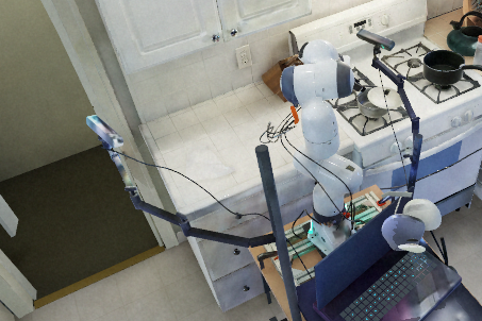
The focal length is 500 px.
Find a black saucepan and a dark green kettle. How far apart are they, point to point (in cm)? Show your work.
Black saucepan: at (446, 63), depth ≈ 243.2 cm
Dark green kettle: at (467, 44), depth ≈ 245.2 cm
Gap across the image ≈ 14.8 cm
Depth gap = 245.2 − 243.2 = 2.0 cm
Straight-line distance = √(gap across the image² + depth gap²) = √(14.8² + 2.0²) = 14.9 cm
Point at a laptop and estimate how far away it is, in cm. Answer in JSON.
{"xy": [376, 275], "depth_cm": 155.3}
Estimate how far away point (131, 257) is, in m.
2.913
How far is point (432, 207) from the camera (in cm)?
130.5
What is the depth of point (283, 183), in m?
2.102
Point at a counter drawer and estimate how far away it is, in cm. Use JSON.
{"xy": [248, 282], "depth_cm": 244.9}
